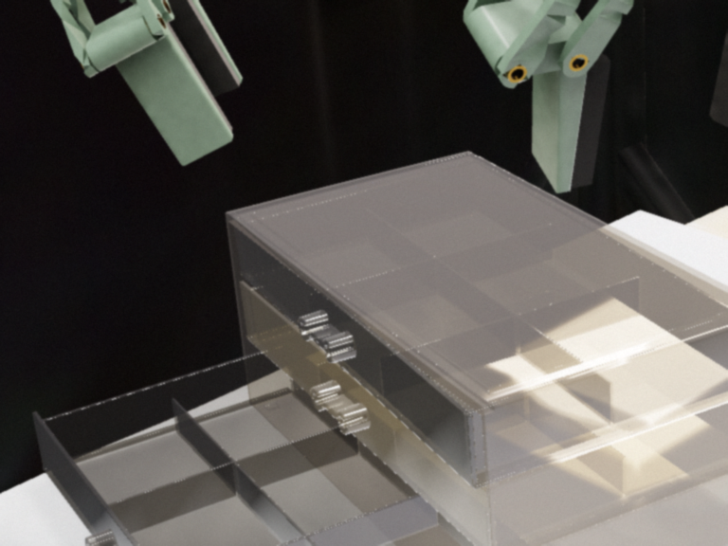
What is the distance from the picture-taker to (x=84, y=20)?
2.035ft

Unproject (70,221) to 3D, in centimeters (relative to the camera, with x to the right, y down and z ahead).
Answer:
(-30.1, -5.3, 173.2)

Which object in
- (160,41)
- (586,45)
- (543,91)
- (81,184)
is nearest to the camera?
(586,45)

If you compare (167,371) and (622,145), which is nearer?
(167,371)

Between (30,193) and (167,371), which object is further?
(167,371)

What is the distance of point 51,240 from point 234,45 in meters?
0.291

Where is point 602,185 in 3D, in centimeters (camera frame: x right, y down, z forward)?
(28.6, -10.5, 202.4)

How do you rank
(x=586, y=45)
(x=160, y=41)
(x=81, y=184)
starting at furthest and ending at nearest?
(x=81, y=184), (x=160, y=41), (x=586, y=45)

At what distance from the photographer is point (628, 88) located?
77.92 inches

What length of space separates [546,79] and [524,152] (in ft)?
5.503

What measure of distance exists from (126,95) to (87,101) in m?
0.041

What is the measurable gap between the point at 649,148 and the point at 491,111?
205mm

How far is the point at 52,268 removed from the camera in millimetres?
1753

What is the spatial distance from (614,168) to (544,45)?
5.021 feet

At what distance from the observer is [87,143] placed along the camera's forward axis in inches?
66.83

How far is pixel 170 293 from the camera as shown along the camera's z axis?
1810mm

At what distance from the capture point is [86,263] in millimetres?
1751

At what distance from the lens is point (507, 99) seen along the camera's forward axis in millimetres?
2147

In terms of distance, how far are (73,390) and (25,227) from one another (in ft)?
0.631

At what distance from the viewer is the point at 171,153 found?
1.755 meters

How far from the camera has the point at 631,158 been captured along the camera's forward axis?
200.0cm

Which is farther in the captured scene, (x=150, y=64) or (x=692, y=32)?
(x=692, y=32)

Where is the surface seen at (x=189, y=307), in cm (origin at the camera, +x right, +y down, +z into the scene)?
(-19.0, 3.8, 183.5)
